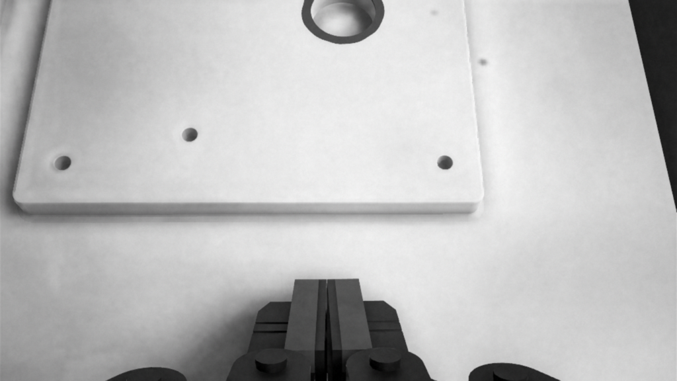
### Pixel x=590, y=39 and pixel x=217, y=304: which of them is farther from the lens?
pixel x=590, y=39

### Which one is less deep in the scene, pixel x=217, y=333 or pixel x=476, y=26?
pixel x=217, y=333

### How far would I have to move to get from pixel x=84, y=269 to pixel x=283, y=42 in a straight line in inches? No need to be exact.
about 3 inches

